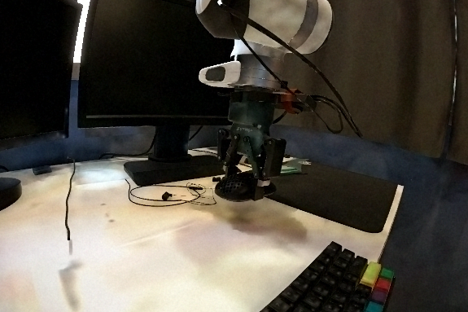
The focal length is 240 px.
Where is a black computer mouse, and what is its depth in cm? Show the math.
Position in the image: (230, 191)
Edge pixels: (215, 187), (252, 187)
Span in pixels = 252 - 215 = 37 px
True span ≈ 6.1 cm
Distance = focal length * true span / span in pixels = 240 * 6.1 / 37 = 39.6 cm
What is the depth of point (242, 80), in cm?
34.0
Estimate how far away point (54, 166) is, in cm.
50.4
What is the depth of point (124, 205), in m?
0.388
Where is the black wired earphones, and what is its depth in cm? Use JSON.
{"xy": [167, 195], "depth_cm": 44.5}
